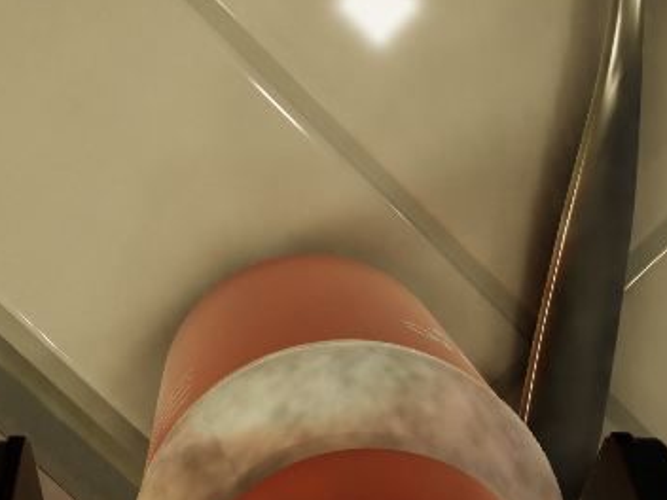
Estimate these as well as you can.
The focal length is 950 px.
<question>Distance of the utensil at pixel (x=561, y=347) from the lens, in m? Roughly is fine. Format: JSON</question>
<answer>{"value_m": 0.15}</answer>
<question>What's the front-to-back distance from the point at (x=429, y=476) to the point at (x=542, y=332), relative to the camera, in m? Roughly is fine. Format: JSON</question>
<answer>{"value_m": 0.07}</answer>
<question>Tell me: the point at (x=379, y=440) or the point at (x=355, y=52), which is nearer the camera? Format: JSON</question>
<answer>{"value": "point at (x=379, y=440)"}</answer>
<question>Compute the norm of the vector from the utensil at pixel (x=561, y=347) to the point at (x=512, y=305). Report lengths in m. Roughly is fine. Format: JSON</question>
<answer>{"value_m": 0.01}</answer>
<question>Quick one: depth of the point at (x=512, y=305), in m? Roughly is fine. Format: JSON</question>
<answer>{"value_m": 0.16}</answer>
